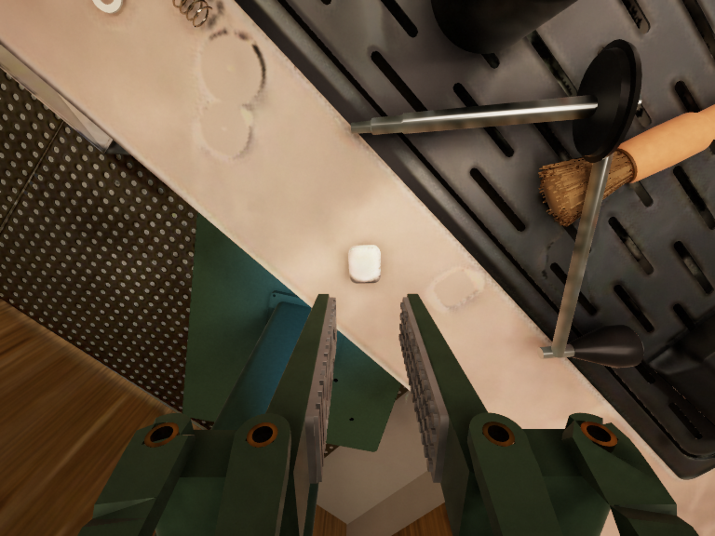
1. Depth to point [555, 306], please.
19.1 cm, roughly.
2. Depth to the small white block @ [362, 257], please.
16.5 cm, roughly.
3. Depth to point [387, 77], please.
15.0 cm, roughly.
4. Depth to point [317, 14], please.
13.9 cm, roughly.
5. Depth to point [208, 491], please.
6.2 cm, roughly.
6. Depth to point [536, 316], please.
18.9 cm, roughly.
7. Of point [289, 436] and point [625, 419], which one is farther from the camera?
Point [625, 419] is farther.
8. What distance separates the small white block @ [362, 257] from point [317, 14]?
About 11.0 cm.
